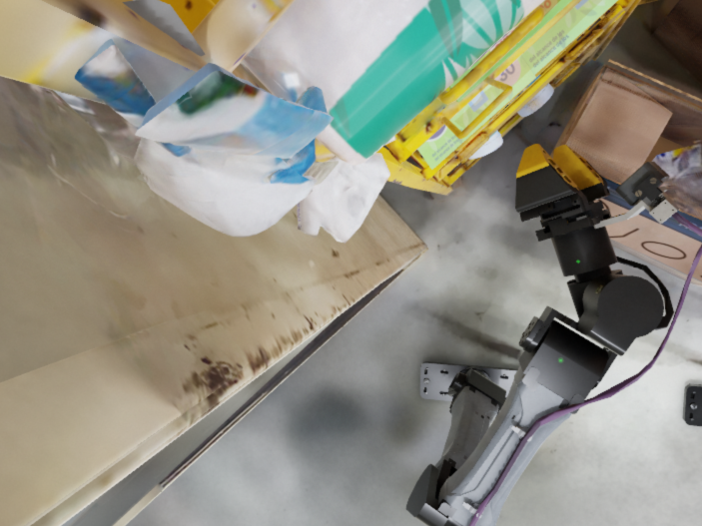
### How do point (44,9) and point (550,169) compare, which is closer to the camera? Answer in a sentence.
Point (44,9) is nearer the lens.

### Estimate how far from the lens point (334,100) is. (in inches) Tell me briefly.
7.0 in or so.

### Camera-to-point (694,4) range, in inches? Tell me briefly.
Maybe 28.8 in.

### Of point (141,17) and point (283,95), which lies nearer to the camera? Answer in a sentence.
Point (141,17) is closer.

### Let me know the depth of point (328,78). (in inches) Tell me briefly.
About 6.8 in.

